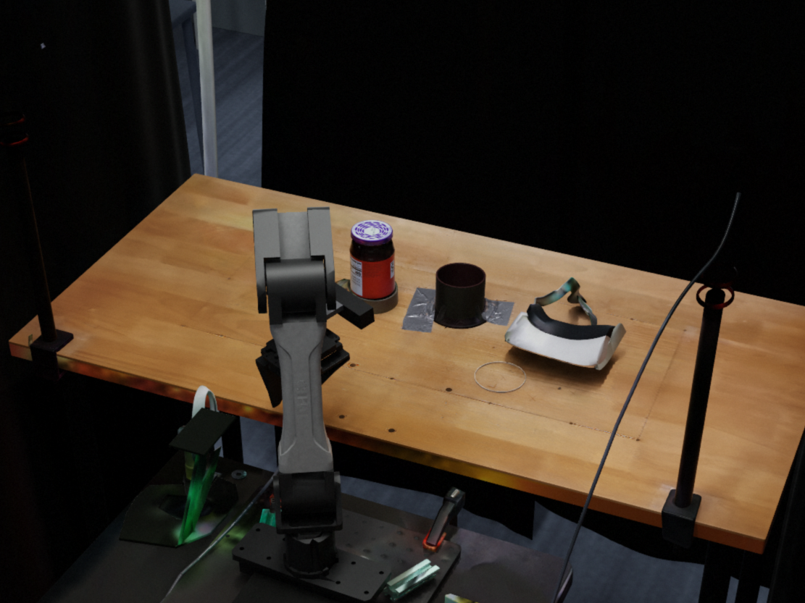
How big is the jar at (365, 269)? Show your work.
True size ≈ 7.1 cm
Edge pixels: (350, 270), (394, 269)
Size in pixels = sqrt((394 - 350)^2 + (270 - 269)^2) = 44 px
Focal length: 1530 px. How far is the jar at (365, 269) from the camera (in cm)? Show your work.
Depth = focal length * true size / size in pixels = 1530 * 7.1 / 44 = 246.9 cm
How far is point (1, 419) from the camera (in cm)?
249.1
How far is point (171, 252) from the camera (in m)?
2.60
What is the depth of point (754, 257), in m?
2.81
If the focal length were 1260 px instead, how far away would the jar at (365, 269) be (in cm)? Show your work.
Depth = focal length * true size / size in pixels = 1260 * 7.1 / 44 = 203.3 cm
